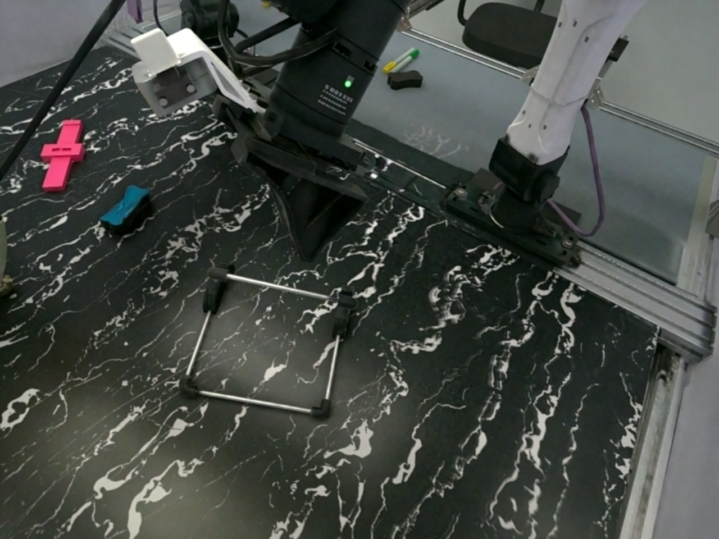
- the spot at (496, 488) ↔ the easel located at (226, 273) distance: 34.2 cm
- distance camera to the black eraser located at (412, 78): 90.8 cm
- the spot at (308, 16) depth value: 25.4 cm
